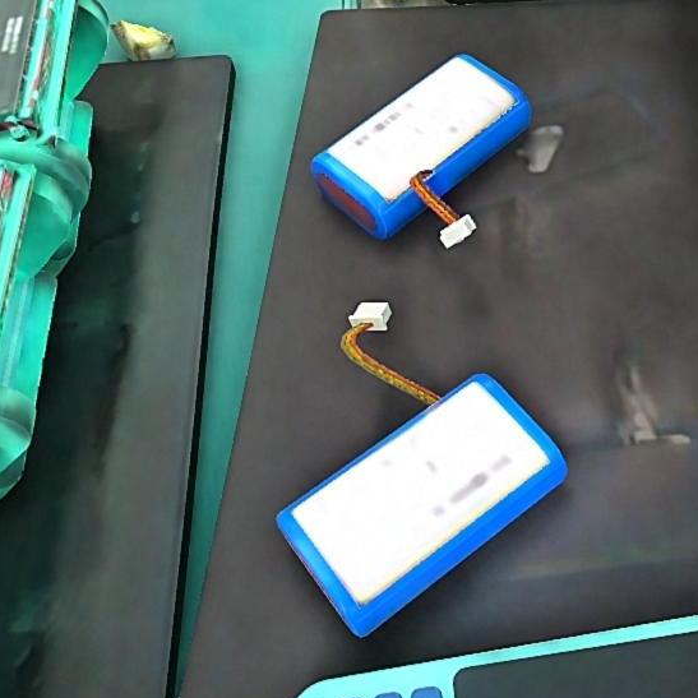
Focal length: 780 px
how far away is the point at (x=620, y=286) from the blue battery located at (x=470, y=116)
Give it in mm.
Estimated: 73 millimetres.
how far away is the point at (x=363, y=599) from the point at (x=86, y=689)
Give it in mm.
Estimated: 81 millimetres.
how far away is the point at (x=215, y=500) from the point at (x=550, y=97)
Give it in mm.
Estimated: 178 millimetres.
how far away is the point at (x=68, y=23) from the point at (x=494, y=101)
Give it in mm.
Estimated: 134 millimetres.
